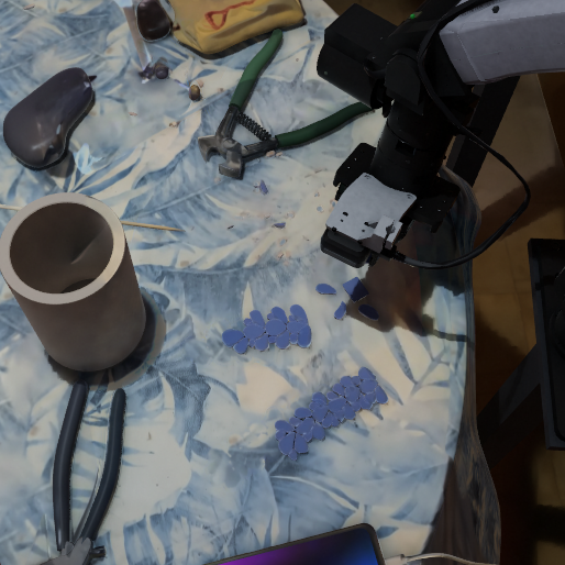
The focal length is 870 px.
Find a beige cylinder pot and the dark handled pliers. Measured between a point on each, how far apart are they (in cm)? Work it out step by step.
Beige cylinder pot: pixel (66, 236), depth ~ 76.8 cm
Dark handled pliers: pixel (62, 489), depth ~ 75.3 cm
Offset in the image plane ~ 21.8 cm
Depth offset = 76.8 - 75.3 = 1.5 cm
Straight-line distance = sqrt(offset in the image plane**2 + depth offset**2) = sqrt(21.8**2 + 1.5**2) = 21.9 cm
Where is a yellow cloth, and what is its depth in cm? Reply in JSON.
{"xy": [202, 22], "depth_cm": 95.9}
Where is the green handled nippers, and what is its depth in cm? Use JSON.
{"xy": [217, 141], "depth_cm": 91.8}
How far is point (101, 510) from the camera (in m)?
0.748
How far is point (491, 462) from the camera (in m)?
1.174
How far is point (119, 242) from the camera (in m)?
0.702
